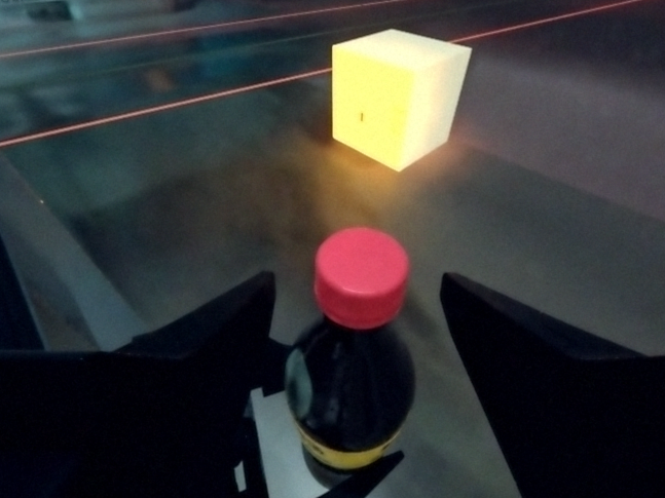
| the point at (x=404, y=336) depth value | 128.3 centimetres |
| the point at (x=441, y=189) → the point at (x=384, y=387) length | 194.3 centimetres |
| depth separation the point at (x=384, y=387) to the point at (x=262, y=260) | 142.5 centimetres |
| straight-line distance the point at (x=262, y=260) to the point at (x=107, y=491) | 154.1 centimetres |
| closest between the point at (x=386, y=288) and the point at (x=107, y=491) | the point at (x=107, y=491) |
